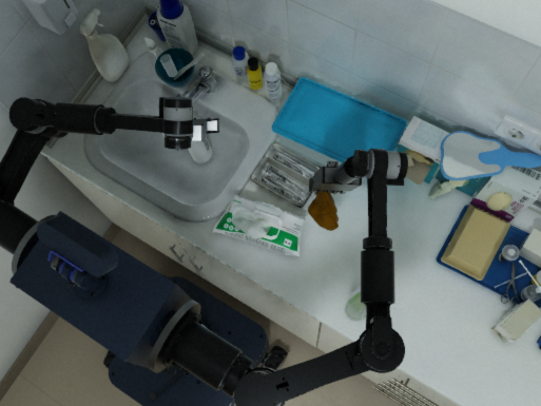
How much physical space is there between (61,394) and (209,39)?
1.62 meters

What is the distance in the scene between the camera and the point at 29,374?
2588 mm

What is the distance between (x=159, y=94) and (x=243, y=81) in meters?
0.29

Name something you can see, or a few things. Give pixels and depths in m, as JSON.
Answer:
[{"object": "blue box lid", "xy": [323, 111], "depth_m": 1.778}, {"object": "orange-brown cloth", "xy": [316, 208], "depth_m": 1.613}, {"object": "beige rectangular container", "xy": [481, 227], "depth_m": 1.702}]

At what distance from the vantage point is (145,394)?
227.1cm

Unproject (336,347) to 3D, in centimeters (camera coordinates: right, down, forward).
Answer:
(22.3, 48.7, 206.2)

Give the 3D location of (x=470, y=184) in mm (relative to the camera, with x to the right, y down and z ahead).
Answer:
(544, -51, 1701)

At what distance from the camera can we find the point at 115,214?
231.5cm

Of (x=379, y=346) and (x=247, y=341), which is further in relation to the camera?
(x=247, y=341)

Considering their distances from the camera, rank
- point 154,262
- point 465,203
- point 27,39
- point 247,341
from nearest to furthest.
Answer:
point 27,39 < point 465,203 < point 247,341 < point 154,262

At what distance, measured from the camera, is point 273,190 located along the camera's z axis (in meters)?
1.84

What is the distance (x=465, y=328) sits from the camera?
66.29 inches

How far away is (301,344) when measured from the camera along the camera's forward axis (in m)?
2.57

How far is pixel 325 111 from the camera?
1777 mm

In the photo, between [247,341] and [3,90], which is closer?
[3,90]

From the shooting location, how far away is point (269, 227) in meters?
1.73

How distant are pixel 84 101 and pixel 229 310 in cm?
95.5

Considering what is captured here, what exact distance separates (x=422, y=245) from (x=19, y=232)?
1.08 m
